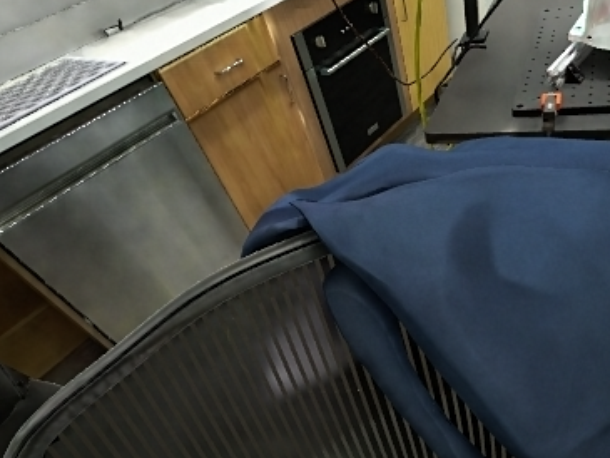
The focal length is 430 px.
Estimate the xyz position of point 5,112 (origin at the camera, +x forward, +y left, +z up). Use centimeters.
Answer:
(139.4, 76.3, 28.3)

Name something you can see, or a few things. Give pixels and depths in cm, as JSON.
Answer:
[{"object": "dishwasher door", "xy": [146, 238], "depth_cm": 150.1}, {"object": "patterned flat rectangle", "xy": [37, 87], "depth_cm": 153.3}, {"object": "blue hoodie", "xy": [564, 383], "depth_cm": 25.1}, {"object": "drawer", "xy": [186, 77], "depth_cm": 152.8}, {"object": "oven door", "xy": [351, 79], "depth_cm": 200.4}, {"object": "cabinet door", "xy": [276, 149], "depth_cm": 181.9}]

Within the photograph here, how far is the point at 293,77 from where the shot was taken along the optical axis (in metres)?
1.818

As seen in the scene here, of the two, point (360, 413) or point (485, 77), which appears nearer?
point (360, 413)

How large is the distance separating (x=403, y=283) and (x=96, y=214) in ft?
4.184

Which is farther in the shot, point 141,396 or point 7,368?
point 7,368

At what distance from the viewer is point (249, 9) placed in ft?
5.329

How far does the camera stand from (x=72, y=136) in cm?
132.4

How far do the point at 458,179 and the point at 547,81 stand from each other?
1.723 feet

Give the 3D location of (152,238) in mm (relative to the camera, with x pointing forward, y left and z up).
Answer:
(1516, 459, -51)

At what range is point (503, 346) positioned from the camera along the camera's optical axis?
0.850ft

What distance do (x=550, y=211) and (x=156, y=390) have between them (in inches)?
12.74

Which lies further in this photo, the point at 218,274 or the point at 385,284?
the point at 218,274

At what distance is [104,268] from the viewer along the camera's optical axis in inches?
56.35

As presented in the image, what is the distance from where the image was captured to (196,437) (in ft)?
1.182

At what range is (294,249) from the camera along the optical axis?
342 mm

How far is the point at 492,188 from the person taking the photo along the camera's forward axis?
0.938 ft

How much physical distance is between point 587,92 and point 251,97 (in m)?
1.248
